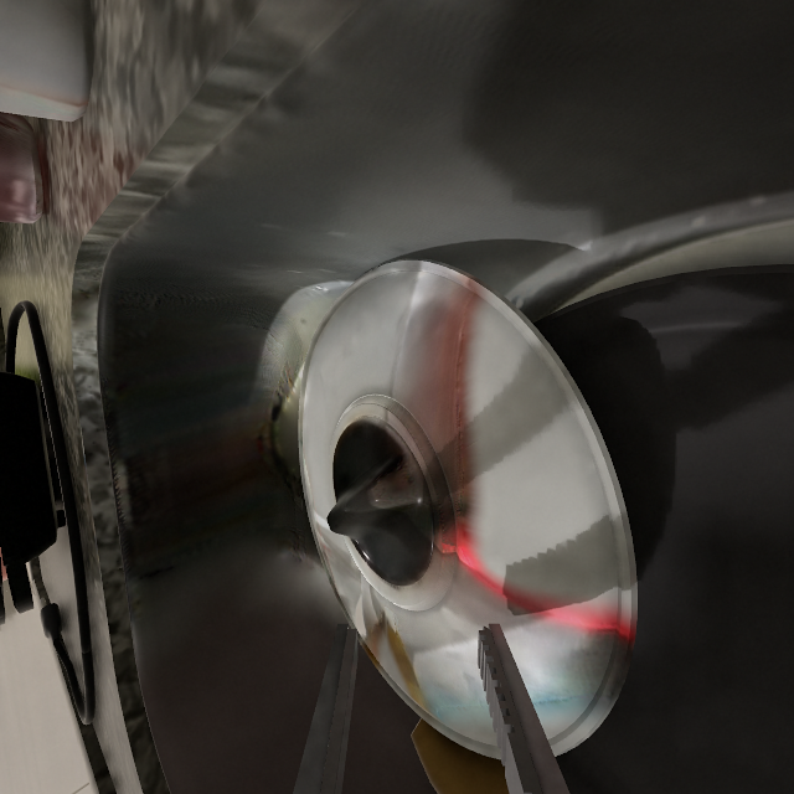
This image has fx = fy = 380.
Relative to the end effector, point (455, 710) falls on the right.
The side of the gripper that point (618, 238) is on is the right.
The pot lid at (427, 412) lies roughly eight centimetres from the fingertips.
